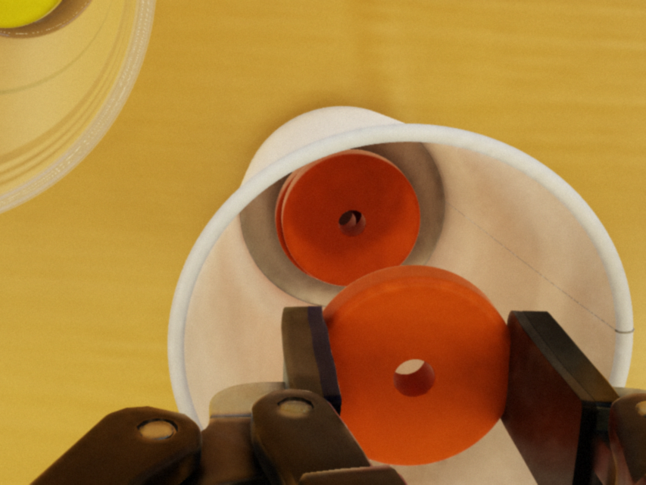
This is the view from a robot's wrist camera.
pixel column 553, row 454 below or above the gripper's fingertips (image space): below
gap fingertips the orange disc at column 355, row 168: 9 cm
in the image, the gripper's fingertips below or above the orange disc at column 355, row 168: below
